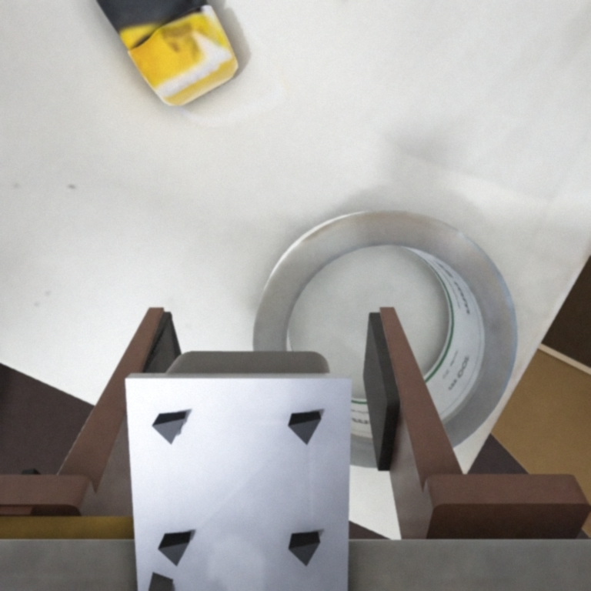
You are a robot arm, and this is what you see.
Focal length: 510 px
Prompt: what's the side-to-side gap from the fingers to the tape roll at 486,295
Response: For the fingers to line up with the tape roll, the hand should shift 8.0 cm to the right.

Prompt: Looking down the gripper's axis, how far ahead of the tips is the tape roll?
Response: Along the gripper's pointing direction, the tape roll lies ahead of the fingertips by 4.6 cm.

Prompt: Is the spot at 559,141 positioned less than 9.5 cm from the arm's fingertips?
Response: no

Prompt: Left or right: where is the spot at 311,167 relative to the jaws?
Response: Relative to my fingers, the spot at 311,167 is on my right.

